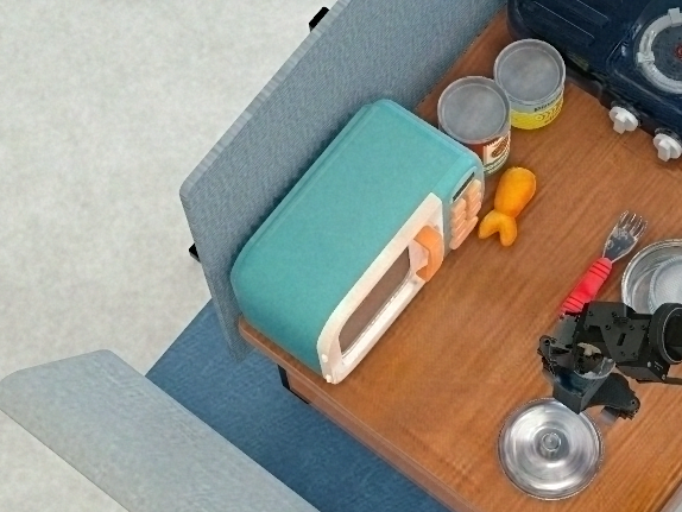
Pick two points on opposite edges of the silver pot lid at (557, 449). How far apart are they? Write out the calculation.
True span ≈ 9.5 cm
Endpoints: (496, 449), (603, 449)
Span in pixels = 603 - 496 = 107 px
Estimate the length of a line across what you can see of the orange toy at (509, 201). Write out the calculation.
True span ≈ 6.3 cm
Endpoints: (497, 231), (523, 168)
Span in pixels = sqrt((523 - 497)^2 + (231 - 168)^2) = 68 px
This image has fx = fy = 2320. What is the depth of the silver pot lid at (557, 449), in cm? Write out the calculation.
Distance from the camera = focal length * true span / span in pixels = 2320 * 9.5 / 107 = 206.0 cm
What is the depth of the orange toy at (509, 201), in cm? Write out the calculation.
Distance from the camera = focal length * true span / span in pixels = 2320 * 6.3 / 68 = 214.9 cm
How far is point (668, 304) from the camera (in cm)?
180.6
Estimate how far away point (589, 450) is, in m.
2.06
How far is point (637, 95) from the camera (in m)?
2.14
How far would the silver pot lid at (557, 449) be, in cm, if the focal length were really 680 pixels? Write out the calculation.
Distance from the camera = focal length * true span / span in pixels = 680 * 9.5 / 107 = 60.4 cm
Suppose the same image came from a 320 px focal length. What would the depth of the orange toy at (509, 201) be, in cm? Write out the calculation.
Distance from the camera = focal length * true span / span in pixels = 320 * 6.3 / 68 = 29.6 cm
